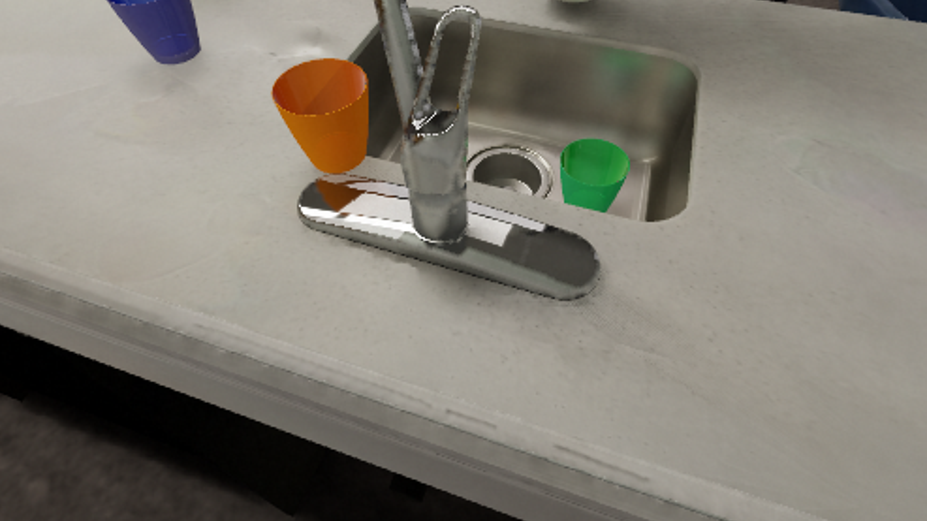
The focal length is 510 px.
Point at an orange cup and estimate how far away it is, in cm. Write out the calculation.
Position in the image: (311, 104)
Edge pixels: (319, 58), (319, 168)
Apparent span = 168 − 58 = 110 px
Real span ≈ 9.5 cm
Distance = focal length × real span / apparent span = 510 × 9.5 / 110 = 44.0 cm
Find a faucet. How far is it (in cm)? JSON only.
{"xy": [431, 226], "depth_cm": 37.9}
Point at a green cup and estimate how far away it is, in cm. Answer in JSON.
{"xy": [597, 175], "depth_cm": 63.5}
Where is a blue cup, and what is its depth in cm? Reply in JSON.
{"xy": [168, 15], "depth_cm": 53.1}
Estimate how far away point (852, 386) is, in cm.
33.6
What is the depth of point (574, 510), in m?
0.237
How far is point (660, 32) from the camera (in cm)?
61.1
